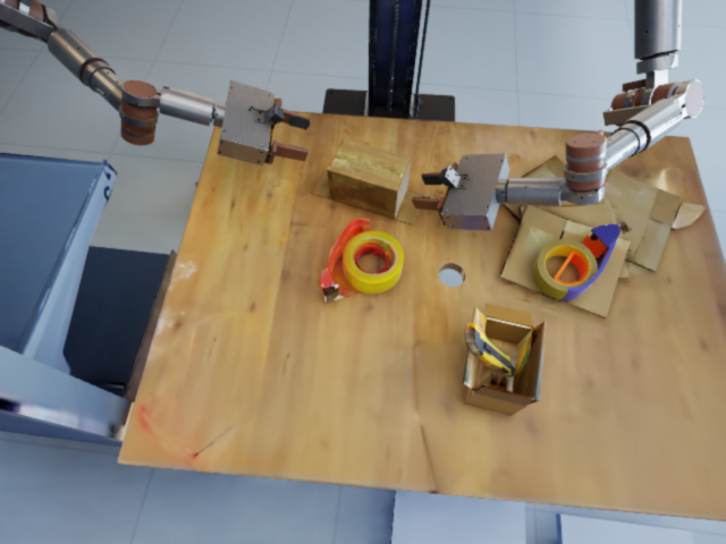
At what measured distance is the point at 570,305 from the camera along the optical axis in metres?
0.860

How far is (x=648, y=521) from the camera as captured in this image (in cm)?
139.6

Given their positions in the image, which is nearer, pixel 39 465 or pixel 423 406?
pixel 423 406

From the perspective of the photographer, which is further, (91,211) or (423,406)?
(423,406)

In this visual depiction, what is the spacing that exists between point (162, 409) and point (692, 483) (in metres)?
0.861

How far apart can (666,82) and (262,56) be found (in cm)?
194.4

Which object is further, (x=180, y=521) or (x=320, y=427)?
(x=180, y=521)

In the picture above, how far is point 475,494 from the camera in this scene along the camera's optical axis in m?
0.718

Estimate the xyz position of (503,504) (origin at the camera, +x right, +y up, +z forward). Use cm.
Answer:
(39.3, -65.4, 129.7)

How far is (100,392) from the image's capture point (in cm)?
70.1

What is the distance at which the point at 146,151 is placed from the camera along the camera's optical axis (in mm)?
2045

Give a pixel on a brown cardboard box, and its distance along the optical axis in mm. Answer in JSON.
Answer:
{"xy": [371, 170], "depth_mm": 877}

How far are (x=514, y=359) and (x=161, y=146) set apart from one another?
72.73 inches

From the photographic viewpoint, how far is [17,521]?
4.585ft

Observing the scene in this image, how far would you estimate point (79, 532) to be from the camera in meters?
1.385

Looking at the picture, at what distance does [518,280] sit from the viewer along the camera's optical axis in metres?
0.869

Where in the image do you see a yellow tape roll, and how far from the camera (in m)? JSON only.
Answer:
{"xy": [361, 238], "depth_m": 0.870}

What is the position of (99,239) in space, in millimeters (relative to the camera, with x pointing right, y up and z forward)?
(-1051, 129, 1842)

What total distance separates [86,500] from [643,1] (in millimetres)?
1896
